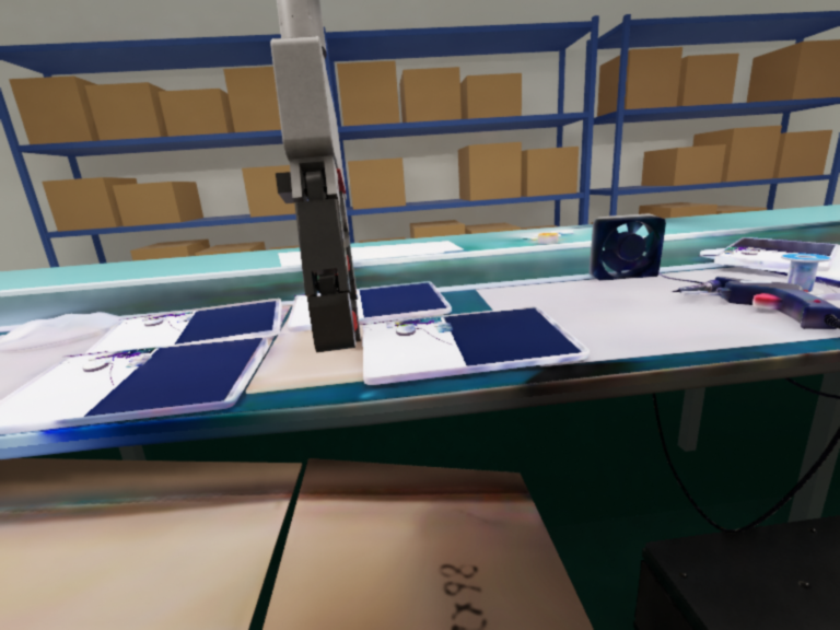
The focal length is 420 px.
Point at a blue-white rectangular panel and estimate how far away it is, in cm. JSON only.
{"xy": [514, 330], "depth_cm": 52.8}
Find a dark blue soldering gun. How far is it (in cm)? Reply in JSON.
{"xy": [818, 308], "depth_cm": 49.7}
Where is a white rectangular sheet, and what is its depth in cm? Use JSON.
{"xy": [395, 249], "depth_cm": 129.9}
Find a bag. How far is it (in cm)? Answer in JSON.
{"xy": [19, 343], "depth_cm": 61.6}
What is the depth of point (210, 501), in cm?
40.8
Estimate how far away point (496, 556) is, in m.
0.357
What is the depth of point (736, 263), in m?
0.778
